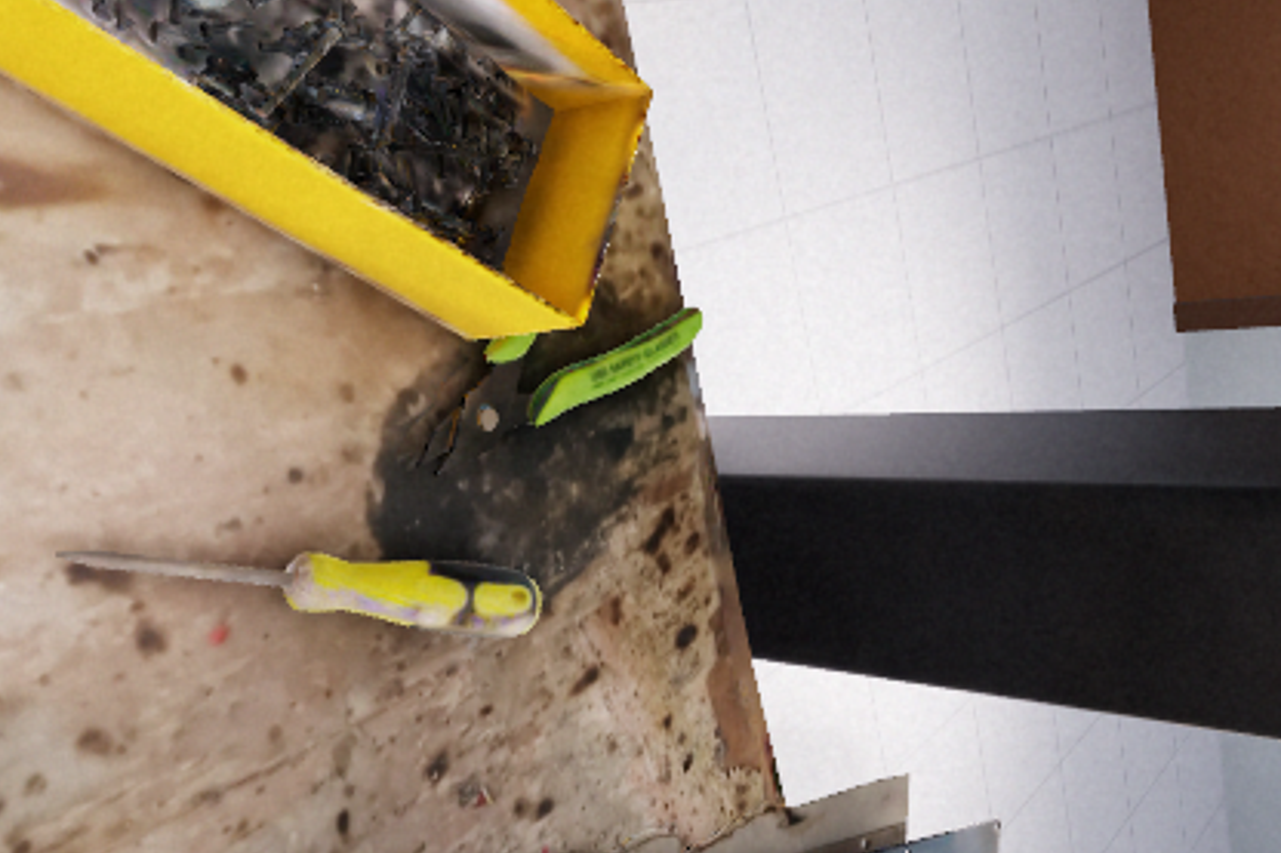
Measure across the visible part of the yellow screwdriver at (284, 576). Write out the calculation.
Real size ≈ 13.8 cm
Edges: (80, 551), (538, 608)
Size in the image = √((538 − 80)² + (608 − 551)²) = 462 px
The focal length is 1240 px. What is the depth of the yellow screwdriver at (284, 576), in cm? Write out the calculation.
Distance from the camera = focal length × real size / size in the image = 1240 × 13.8 / 462 = 37.0 cm
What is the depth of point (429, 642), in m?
0.417
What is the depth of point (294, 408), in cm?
37.3
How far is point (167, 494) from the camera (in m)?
0.346
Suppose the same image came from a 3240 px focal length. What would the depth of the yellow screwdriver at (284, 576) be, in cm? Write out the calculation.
Distance from the camera = focal length × real size / size in the image = 3240 × 13.8 / 462 = 96.8 cm
